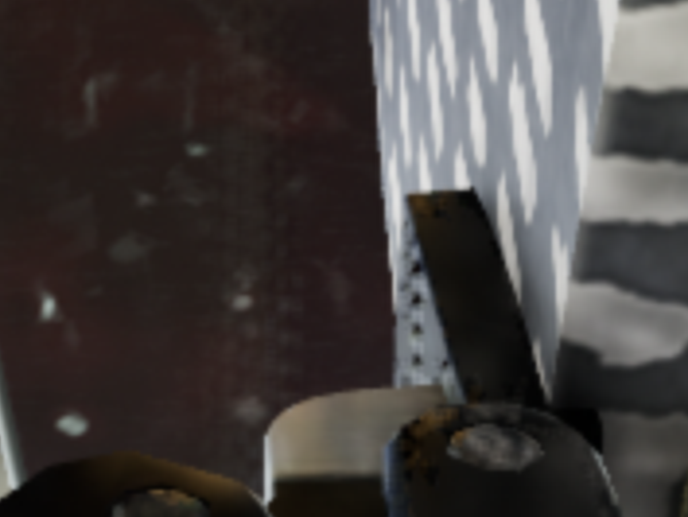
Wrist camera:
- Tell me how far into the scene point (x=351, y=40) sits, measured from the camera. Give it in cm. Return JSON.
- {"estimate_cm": 52.9}
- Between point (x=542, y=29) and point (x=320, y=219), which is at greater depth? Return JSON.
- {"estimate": "point (x=320, y=219)"}
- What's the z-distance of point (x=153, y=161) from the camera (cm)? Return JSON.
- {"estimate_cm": 55.0}
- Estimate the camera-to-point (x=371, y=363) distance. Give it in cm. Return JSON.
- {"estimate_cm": 58.9}
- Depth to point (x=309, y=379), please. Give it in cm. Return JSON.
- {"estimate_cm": 59.3}
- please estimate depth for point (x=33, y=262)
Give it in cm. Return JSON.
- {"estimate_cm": 57.0}
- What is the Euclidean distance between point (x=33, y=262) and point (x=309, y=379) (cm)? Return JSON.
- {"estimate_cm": 7.5}
